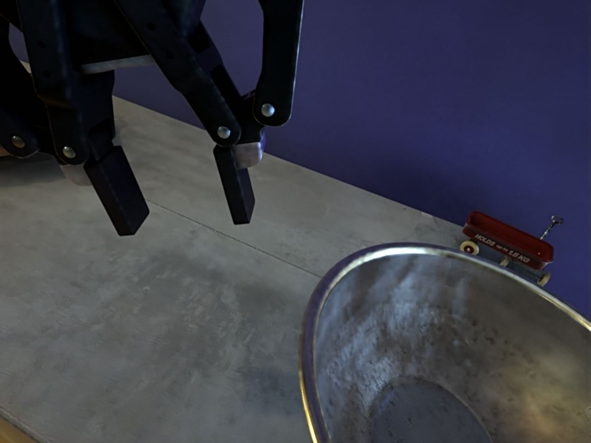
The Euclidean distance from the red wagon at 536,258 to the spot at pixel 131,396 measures 0.422 m.
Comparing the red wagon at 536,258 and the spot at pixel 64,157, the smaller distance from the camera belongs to the spot at pixel 64,157.
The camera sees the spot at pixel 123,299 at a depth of 0.282 m.
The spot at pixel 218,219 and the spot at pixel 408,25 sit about 0.341 m from each other.
